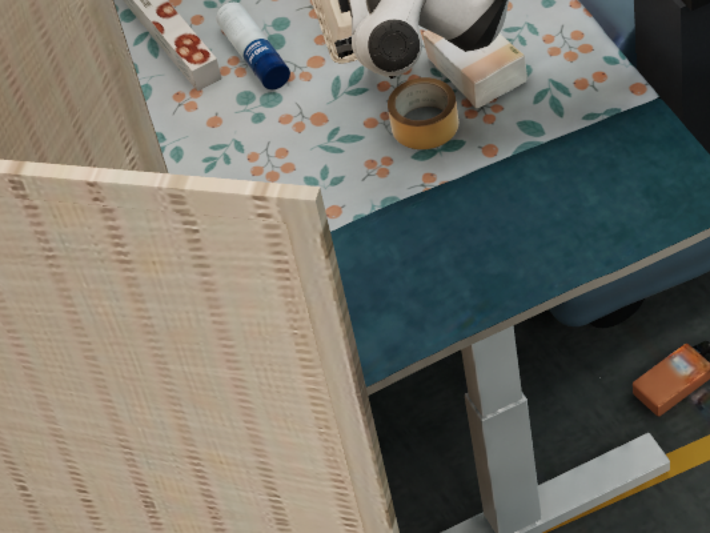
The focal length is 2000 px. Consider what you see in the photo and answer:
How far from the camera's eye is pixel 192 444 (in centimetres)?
183.1

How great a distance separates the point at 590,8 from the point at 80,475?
1688 mm

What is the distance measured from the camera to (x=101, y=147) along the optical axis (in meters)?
2.186

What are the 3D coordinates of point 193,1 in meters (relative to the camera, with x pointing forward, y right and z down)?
(3.160, -0.255, -0.418)

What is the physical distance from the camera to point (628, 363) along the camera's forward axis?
3.512 meters

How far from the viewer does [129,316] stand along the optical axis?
5.564 ft

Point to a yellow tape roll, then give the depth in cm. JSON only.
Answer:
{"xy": [433, 91], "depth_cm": 290.6}

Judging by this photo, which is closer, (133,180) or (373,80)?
(133,180)

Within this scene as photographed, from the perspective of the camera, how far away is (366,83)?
9.799 feet

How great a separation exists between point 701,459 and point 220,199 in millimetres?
1988

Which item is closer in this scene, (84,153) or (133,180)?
(133,180)

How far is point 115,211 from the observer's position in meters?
1.587

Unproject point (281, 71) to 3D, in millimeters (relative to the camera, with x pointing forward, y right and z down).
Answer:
(2982, -109, -291)

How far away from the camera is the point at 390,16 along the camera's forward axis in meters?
2.645

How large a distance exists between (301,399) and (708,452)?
1769 mm

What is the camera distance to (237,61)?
305.6 centimetres

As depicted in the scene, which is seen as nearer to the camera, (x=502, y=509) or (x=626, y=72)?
(x=626, y=72)

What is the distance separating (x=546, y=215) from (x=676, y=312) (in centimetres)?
87.2
